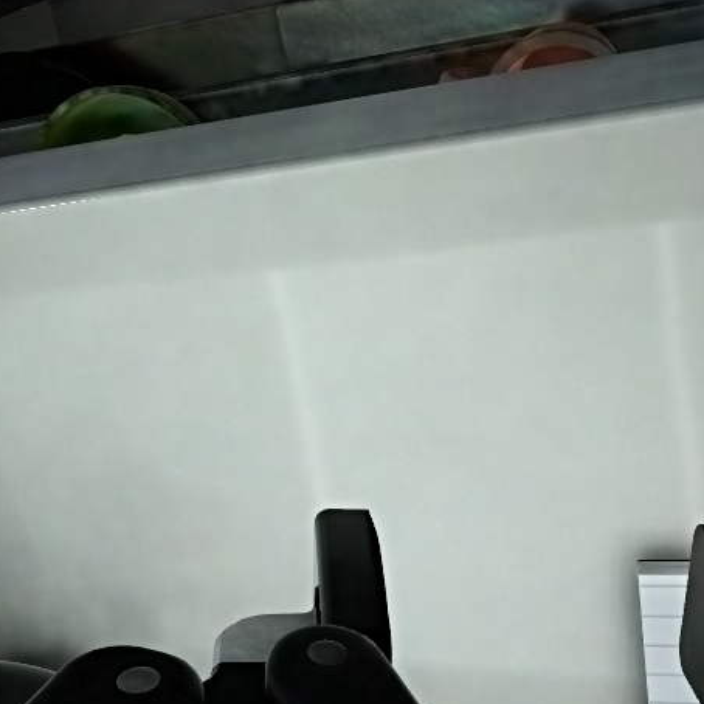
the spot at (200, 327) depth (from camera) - 29.4 centimeters
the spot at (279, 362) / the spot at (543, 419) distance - 6.3 centimeters
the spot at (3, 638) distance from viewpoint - 35.3 centimeters
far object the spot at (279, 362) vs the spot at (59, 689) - the spot at (279, 362)
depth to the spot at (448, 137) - 26.4 centimeters
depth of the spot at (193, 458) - 31.1 centimeters
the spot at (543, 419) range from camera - 28.7 centimeters
